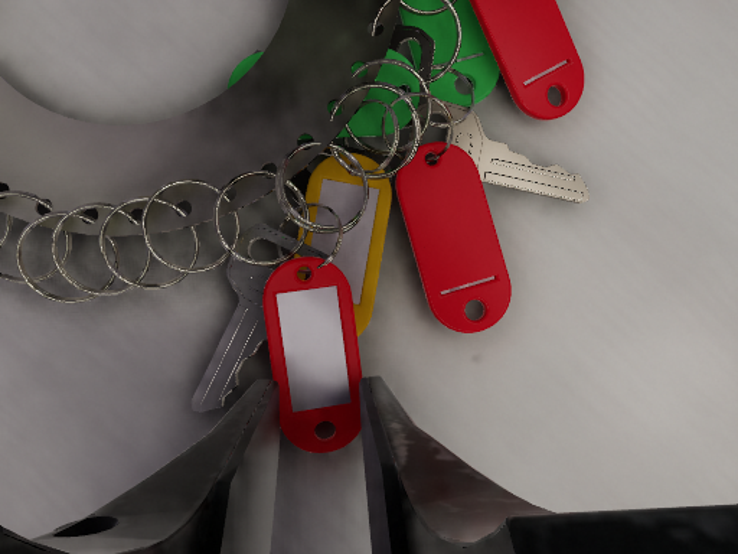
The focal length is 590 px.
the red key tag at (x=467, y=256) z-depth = 14.9cm.
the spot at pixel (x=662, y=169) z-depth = 16.1cm.
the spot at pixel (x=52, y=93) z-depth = 15.7cm.
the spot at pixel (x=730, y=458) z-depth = 15.6cm.
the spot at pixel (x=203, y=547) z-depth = 7.9cm.
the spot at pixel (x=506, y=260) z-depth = 15.8cm.
